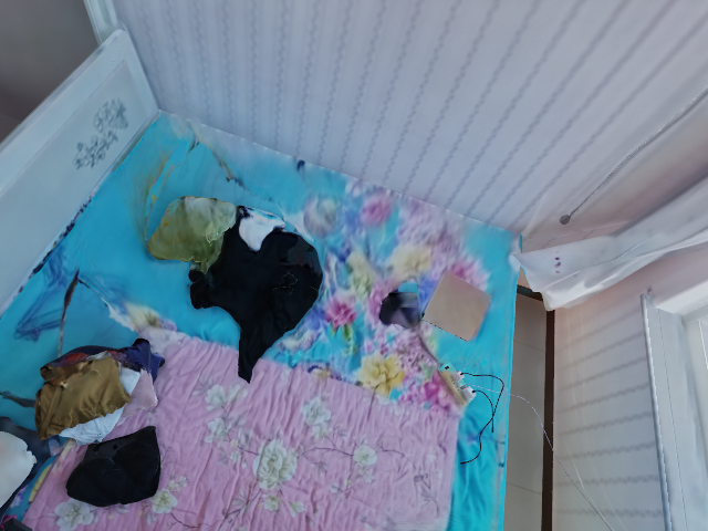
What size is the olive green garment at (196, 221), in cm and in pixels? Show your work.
Physical span ≈ 30.8 cm
Edge pixels: (177, 259), (209, 198)
Apparent span = √((209 − 177)² + (259 − 198)²) = 69 px
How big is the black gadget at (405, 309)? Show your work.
Physical span ≈ 18.2 cm
Edge pixels: (380, 308), (419, 310)
Apparent span = √((419 − 380)² + (310 − 308)²) = 39 px
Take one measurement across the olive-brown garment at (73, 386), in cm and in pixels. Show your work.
Physical span ≈ 19.1 cm
Edge pixels: (67, 366), (86, 422)
Apparent span = √((86 − 67)² + (422 − 366)²) = 59 px
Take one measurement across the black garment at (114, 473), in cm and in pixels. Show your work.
Physical span ≈ 22.5 cm
Edge pixels: (105, 441), (124, 504)
Apparent span = √((124 − 105)² + (504 − 441)²) = 66 px
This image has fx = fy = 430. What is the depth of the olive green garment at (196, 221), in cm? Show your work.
Distance = focal length × physical span / apparent span = 430 × 30.8 / 69 = 191.9 cm
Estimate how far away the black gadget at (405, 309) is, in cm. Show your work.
Distance = focal length × physical span / apparent span = 430 × 18.2 / 39 = 200.7 cm
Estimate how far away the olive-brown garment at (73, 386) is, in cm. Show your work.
Distance = focal length × physical span / apparent span = 430 × 19.1 / 59 = 139.2 cm
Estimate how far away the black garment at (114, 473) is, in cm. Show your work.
Distance = focal length × physical span / apparent span = 430 × 22.5 / 66 = 146.6 cm
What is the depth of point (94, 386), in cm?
136.8
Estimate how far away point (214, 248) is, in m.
1.879
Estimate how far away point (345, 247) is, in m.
2.057
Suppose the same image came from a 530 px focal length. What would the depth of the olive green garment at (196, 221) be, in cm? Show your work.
Distance = focal length × physical span / apparent span = 530 × 30.8 / 69 = 236.6 cm
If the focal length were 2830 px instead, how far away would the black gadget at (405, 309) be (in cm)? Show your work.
Distance = focal length × physical span / apparent span = 2830 × 18.2 / 39 = 1320.7 cm
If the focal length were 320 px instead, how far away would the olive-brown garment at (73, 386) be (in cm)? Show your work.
Distance = focal length × physical span / apparent span = 320 × 19.1 / 59 = 103.6 cm
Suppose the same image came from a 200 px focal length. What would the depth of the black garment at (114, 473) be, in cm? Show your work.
Distance = focal length × physical span / apparent span = 200 × 22.5 / 66 = 68.2 cm
